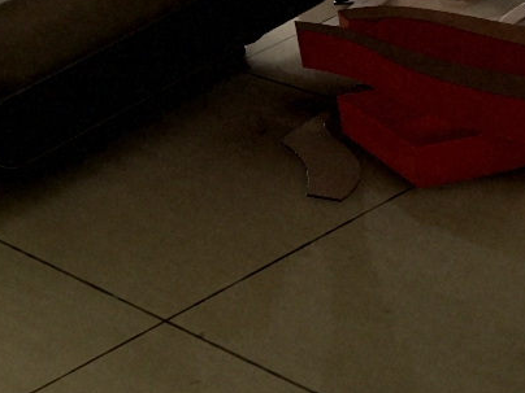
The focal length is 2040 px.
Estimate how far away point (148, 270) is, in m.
1.839
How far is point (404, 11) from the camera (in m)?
2.079
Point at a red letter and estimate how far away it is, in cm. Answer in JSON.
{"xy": [329, 48], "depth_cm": 206.3}
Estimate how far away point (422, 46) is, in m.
2.058
